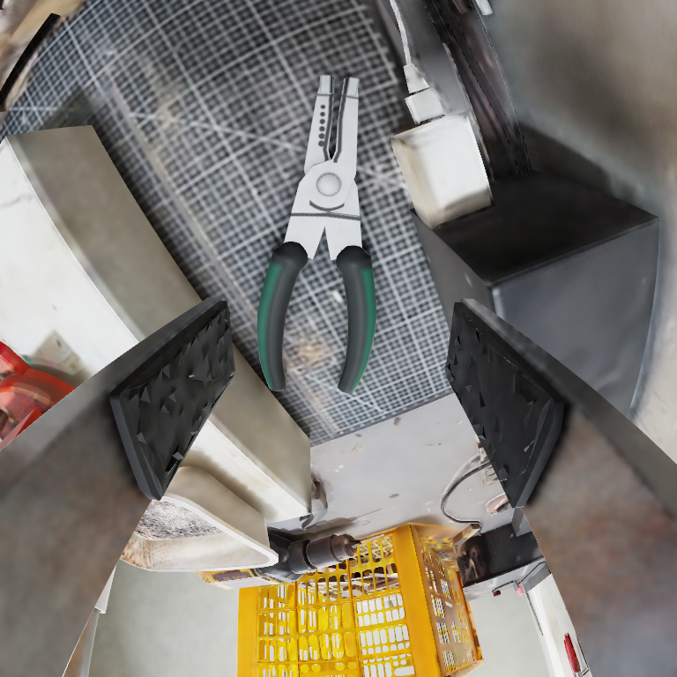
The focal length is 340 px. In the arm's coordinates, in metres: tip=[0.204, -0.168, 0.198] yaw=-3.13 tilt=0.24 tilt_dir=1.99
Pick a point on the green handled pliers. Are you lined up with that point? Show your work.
Green handled pliers: at (313, 205)
Going straight down, the gripper lands at: (324, 224)
Gap right in the picture ≈ -0.006 m
Gap up in the picture ≈ 0.014 m
Picture right, in the arm's axes = (cos(yaw), sin(yaw)) = (cos(-3.13), sin(-3.13)) = (-1.000, -0.012)
Picture up, in the arm's axes = (-sin(yaw), cos(yaw)) = (0.012, -1.000)
Move = gap right × picture right + gap up × picture up = -0.006 × (-1.000, -0.012) + 0.014 × (0.012, -1.000) = (0.006, -0.014) m
New position = tip + move = (0.204, -0.168) + (0.006, -0.014) = (0.210, -0.182) m
Length of the move = √(0.006² + (-0.014)²) = 0.015 m
Lined up (within 0.02 m)? 0.015 < 0.02, so yes
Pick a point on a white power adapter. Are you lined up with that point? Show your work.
White power adapter: at (463, 190)
Going straight down, the gripper lands at: (324, 224)
Gap right in the picture ≈ 0.060 m
Gap up in the picture ≈ 0.030 m
Picture right, in the arm's axes = (cos(yaw), sin(yaw)) = (cos(-3.13), sin(-3.13)) = (-1.000, -0.012)
Picture up, in the arm's axes = (-sin(yaw), cos(yaw)) = (0.012, -1.000)
Move = gap right × picture right + gap up × picture up = 0.060 × (-1.000, -0.012) + 0.030 × (0.012, -1.000) = (-0.060, -0.031) m
New position = tip + move = (0.204, -0.168) + (-0.060, -0.031) = (0.144, -0.199) m
Length of the move = √((-0.060)² + (-0.031)²) = 0.068 m
Lined up (within 0.02 m)? 0.068 ≥ 0.02, so no
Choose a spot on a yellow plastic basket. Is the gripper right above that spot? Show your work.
Yellow plastic basket: at (425, 642)
Going straight down, the gripper lands at: (324, 224)
Gap right in the picture ≈ 0.094 m
Gap up in the picture ≈ -0.399 m
Picture right, in the arm's axes = (cos(yaw), sin(yaw)) = (cos(-3.13), sin(-3.13)) = (-1.000, -0.012)
Picture up, in the arm's axes = (-sin(yaw), cos(yaw)) = (0.012, -1.000)
Move = gap right × picture right + gap up × picture up = 0.094 × (-1.000, -0.012) + (-0.399) × (0.012, -1.000) = (-0.099, 0.398) m
New position = tip + move = (0.204, -0.168) + (-0.099, 0.398) = (0.105, 0.230) m
Length of the move = √((-0.099)² + 0.398²) = 0.410 m
Lined up (within 0.02 m)? 0.410 ≥ 0.02, so no
